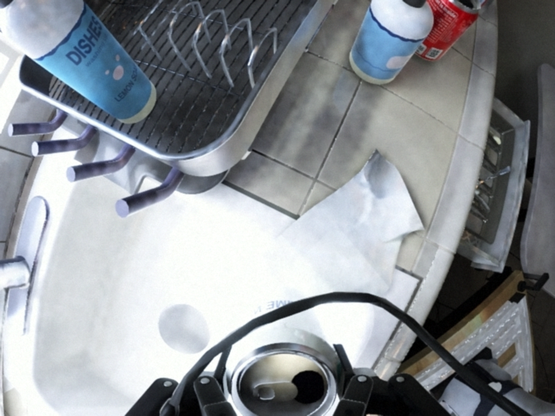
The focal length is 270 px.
Find the distance between the paper towel @ (347, 251) and the camera.
(A) 14.6 cm
(B) 28.5 cm
(C) 7.5 cm
(D) 3.8 cm
B
depth from camera for the open drawer @ (472, 247)
(A) 76.7 cm
(B) 44.5 cm
B
Of pixel (399, 79) and the grey metal dish rack @ (240, 139), is the latter farther from the camera?
(A) Yes
(B) No
B
For this image, determine the depth of the blue bottle @ (101, 77).
(A) 15.4 cm
(B) 7.5 cm
A
For the log: distance between pixel (274, 80) and the paper towel @ (347, 251)?
(A) 10.6 cm
(B) 19.0 cm
(C) 34.1 cm
(D) 61.2 cm
B
If I'm looking through this camera, how far away is pixel (152, 147)?
(A) 26.9 cm
(B) 17.5 cm
B
